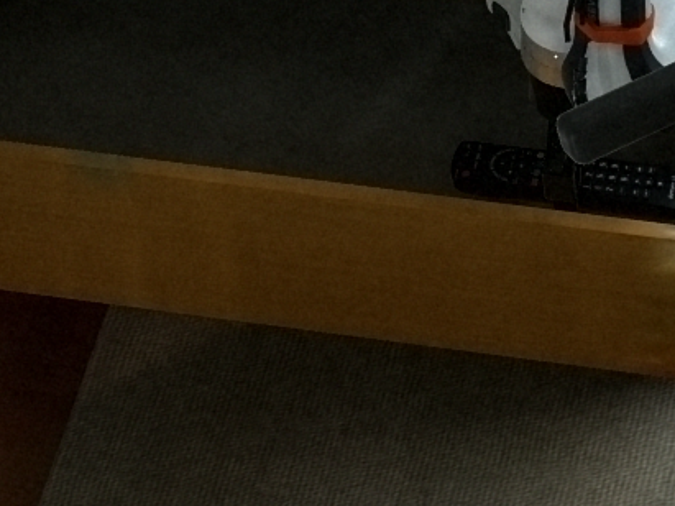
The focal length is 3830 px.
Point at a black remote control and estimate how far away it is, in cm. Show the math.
Position in the image: (662, 201)
Edge pixels: (631, 216), (637, 162)
Span in the image = √((637 - 631)² + (216 - 162)²) = 54 px
True span ≈ 5.1 cm
Distance from the camera = focal length × true span / span in the image = 3830 × 5.1 / 54 = 361.7 cm
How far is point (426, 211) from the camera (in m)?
3.32
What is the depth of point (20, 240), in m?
3.48
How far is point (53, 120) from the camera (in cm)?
362.5
